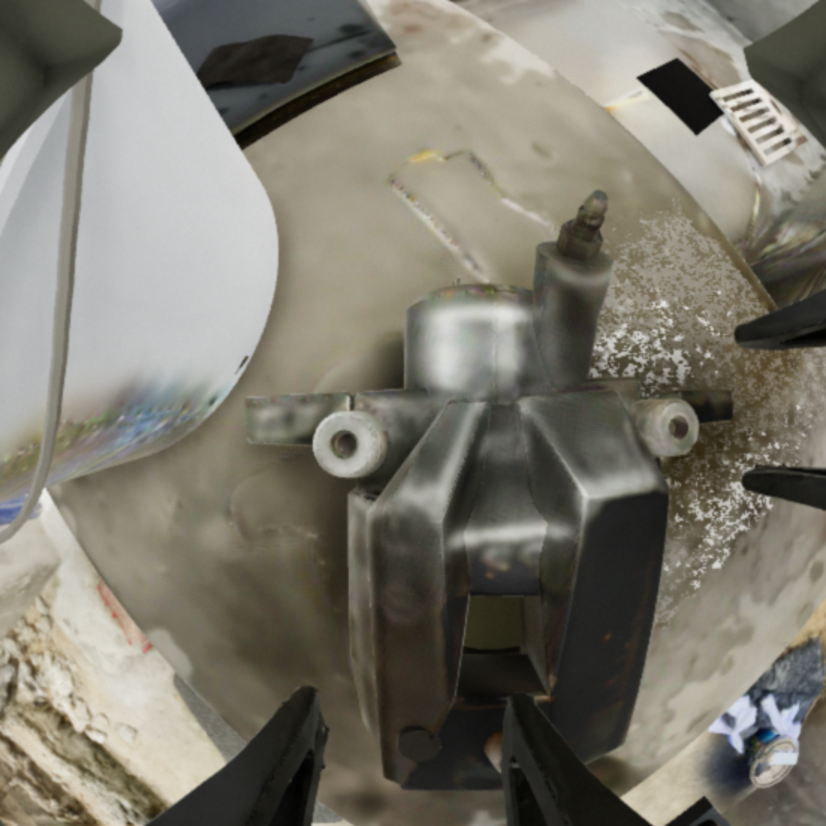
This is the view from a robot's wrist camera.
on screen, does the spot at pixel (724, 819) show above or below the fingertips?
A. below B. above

A

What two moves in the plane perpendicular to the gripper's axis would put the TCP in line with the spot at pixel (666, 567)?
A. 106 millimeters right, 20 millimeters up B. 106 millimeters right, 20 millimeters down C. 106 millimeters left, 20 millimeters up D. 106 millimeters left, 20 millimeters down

B

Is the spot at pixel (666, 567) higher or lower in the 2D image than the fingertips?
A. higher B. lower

A

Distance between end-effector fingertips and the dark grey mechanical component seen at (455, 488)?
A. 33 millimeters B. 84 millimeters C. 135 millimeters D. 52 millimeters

D

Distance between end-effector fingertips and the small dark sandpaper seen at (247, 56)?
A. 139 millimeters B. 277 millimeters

B

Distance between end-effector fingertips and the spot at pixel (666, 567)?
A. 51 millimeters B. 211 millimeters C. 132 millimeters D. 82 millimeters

C

